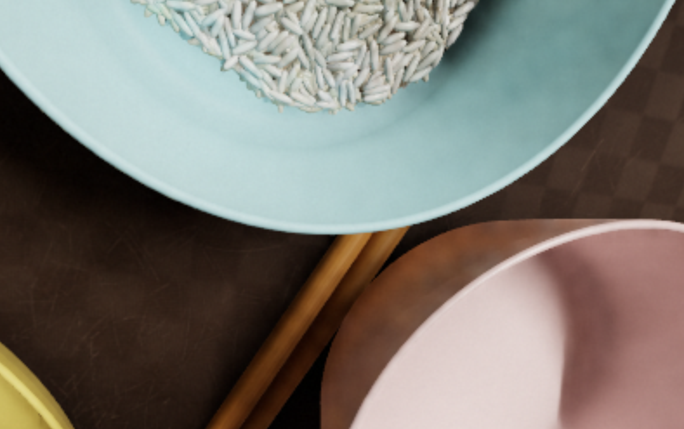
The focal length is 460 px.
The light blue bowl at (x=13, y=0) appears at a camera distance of 6.8 centimetres.
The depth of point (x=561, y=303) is 15.5 centimetres.
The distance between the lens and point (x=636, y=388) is 15.3 centimetres.
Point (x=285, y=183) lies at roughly 9.1 centimetres from the camera.
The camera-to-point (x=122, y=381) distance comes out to 12.0 centimetres.
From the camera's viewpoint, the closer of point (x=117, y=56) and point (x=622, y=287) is point (x=117, y=56).
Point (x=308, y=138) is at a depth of 11.5 centimetres.
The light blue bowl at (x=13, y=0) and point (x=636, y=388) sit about 18.7 centimetres from each other.
